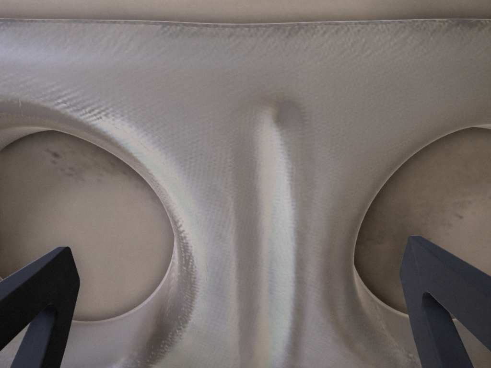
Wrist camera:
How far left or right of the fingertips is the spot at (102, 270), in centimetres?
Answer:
5 to the left
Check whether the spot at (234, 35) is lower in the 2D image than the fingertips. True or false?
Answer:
false
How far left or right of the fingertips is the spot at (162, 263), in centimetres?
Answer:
3 to the left
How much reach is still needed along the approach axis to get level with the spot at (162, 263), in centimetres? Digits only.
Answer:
2
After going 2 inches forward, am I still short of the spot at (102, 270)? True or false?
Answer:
false
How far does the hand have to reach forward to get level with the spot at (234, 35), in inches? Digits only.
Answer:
1
